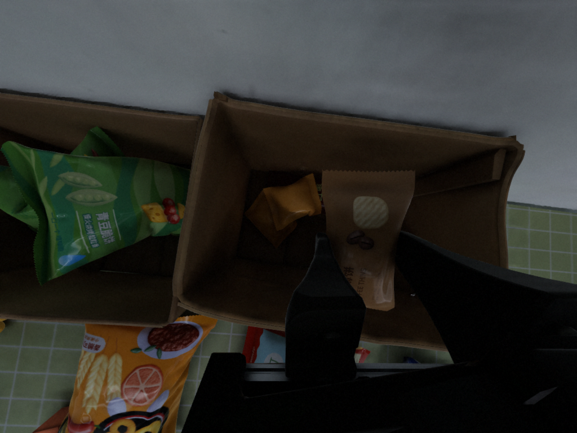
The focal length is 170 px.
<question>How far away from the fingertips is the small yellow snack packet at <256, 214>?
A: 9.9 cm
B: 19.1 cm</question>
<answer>B</answer>
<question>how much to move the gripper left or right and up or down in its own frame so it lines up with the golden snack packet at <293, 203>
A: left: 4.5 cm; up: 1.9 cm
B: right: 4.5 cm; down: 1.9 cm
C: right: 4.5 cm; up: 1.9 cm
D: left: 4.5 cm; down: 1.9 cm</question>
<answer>D</answer>
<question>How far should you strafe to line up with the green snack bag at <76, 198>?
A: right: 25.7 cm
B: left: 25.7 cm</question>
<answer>B</answer>
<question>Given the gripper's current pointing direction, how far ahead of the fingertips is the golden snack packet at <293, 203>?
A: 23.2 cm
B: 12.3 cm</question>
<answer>B</answer>
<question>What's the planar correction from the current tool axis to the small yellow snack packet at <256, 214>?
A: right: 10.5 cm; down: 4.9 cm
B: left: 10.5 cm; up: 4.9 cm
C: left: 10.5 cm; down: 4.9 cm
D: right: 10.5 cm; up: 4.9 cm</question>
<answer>C</answer>
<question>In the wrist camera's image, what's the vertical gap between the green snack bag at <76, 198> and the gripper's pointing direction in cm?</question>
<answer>Up: 1.3 cm.</answer>
